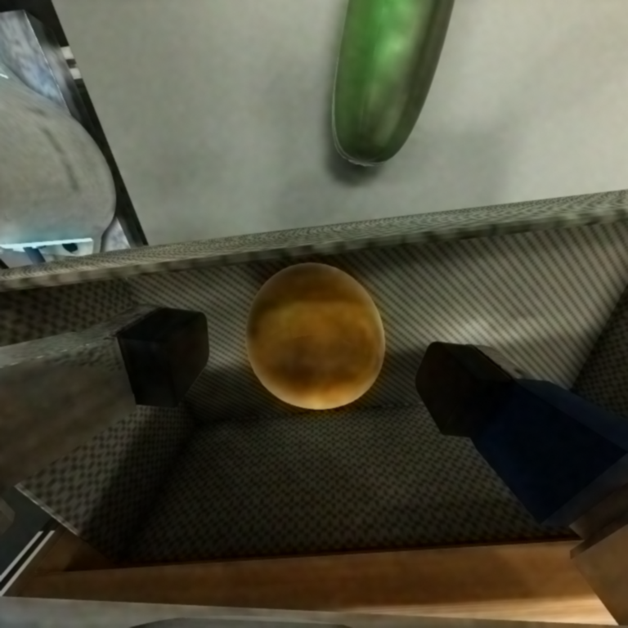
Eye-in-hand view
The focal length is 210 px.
Question: Can you see whether the orange yellow ball near (290, 342) or pixel (539, 109) is farther from the camera?
Answer: pixel (539, 109)

Question: Based on this photo, what's the distance between the orange yellow ball near (290, 342) and pixel (169, 262)? Use cm. Just the number.
Answer: 3.0

Question: How far is it from pixel (124, 345) over to pixel (262, 223)? Use cm. Just the number.
Answer: 16.6

Question: Compare pixel (262, 223) with pixel (345, 313): which one is closer to the camera?
Answer: pixel (345, 313)

Question: Kindly provide the distance between pixel (345, 171) and pixel (539, 109). Use cm. Just the number.
Answer: 14.3

Question: distance pixel (322, 513) and pixel (345, 313)
Use cm. Just the number.
Answer: 10.4

Question: does pixel (322, 513) sit closer to the lens than pixel (124, 345) does
(yes/no)
Answer: no

Question: Depth-wise, pixel (345, 171) or pixel (169, 262): which comes first?
Answer: pixel (169, 262)

